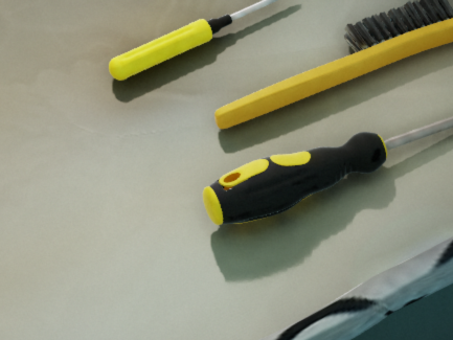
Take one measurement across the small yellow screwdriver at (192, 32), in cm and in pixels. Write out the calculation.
Actual size ≈ 1.5 cm
Opposite edges: (188, 24), (198, 45)
Size in the image = √((198 − 188)² + (45 − 24)²) = 23 px
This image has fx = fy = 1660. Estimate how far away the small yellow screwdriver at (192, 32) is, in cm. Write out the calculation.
Depth = focal length × actual size / size in the image = 1660 × 1.5 / 23 = 108.3 cm
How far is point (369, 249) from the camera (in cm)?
94.1
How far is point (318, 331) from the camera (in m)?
0.91
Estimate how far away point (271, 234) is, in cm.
95.0
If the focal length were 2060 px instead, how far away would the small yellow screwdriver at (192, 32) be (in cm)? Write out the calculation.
Depth = focal length × actual size / size in the image = 2060 × 1.5 / 23 = 134.3 cm
